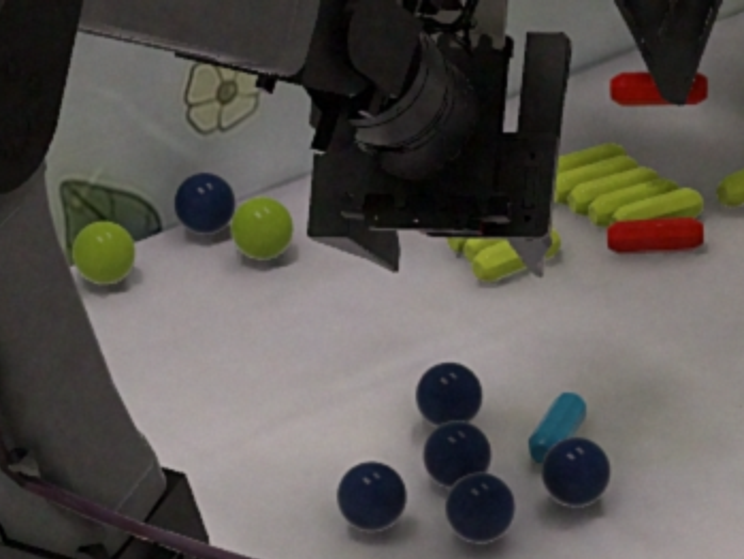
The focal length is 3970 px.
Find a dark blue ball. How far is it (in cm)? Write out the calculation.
Pixel: (480, 504)
Opposite edges: (480, 472), (480, 544)
Size in pixels = 544 − 472 = 72 px
True size ≈ 3.4 cm
Distance from the camera = focal length × true size ÷ size in pixels = 3970 × 3.4 ÷ 72 = 187.5 cm
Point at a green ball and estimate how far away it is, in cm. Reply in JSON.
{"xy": [250, 222], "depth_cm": 213.4}
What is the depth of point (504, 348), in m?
2.061
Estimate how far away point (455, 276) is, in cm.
212.9
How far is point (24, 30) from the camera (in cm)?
147.1
